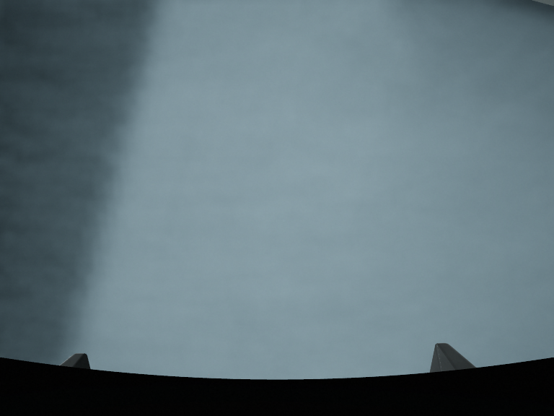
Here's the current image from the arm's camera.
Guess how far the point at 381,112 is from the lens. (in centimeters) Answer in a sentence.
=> The picture puts the point at 381,112 at a depth of 99.4 cm.
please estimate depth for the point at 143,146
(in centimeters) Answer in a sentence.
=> The camera is separated from the point at 143,146 by 99.9 cm.
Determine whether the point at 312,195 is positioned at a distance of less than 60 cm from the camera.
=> no
